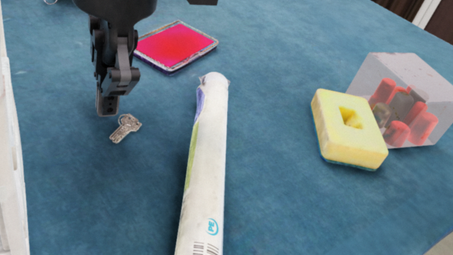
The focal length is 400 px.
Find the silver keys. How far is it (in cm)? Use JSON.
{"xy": [129, 125], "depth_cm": 44.4}
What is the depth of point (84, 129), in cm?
43.1
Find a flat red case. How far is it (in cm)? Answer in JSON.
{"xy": [192, 43], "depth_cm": 59.7}
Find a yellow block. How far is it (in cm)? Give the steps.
Position in the image: (335, 126)
Endpoints: (312, 122), (383, 137)
Size in pixels = sqrt((383 - 312)**2 + (137 - 122)**2) = 73 px
Real size ~ 8.4 cm
Depth = focal length * real size / size in pixels = 400 * 8.4 / 73 = 46.0 cm
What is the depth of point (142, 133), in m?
0.44
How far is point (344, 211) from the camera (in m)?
0.41
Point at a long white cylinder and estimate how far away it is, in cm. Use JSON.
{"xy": [202, 175], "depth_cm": 36.2}
